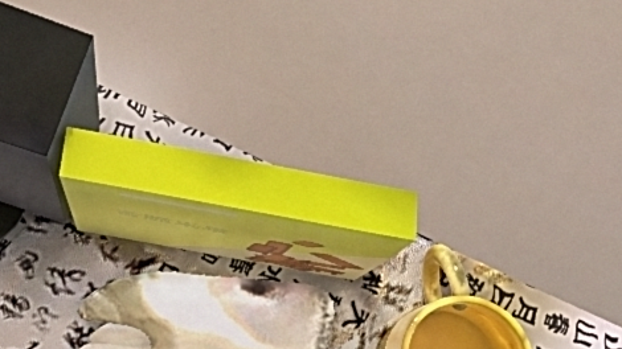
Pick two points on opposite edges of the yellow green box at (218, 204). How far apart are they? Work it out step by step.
Real span: about 21.6 cm
Edge pixels: (59, 176), (414, 240)
Span in the image = sqrt((414 - 59)^2 + (240 - 176)^2) = 361 px
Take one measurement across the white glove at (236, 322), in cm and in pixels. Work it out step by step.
Real span: about 18.8 cm
Edge pixels: (79, 347), (333, 308)
Span in the image = sqrt((333 - 79)^2 + (347 - 308)^2) = 257 px
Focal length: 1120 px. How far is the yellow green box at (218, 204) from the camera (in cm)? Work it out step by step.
Distance = focal length * real span / span in the image = 1120 * 21.6 / 361 = 67.0 cm
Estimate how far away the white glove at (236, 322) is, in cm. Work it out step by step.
Distance = focal length * real span / span in the image = 1120 * 18.8 / 257 = 81.9 cm
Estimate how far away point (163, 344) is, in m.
0.811
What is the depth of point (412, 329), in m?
0.794
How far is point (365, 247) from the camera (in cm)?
72.9
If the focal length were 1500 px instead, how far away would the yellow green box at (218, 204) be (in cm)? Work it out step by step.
Distance = focal length * real span / span in the image = 1500 * 21.6 / 361 = 89.8 cm
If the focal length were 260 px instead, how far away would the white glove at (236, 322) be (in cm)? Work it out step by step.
Distance = focal length * real span / span in the image = 260 * 18.8 / 257 = 19.0 cm
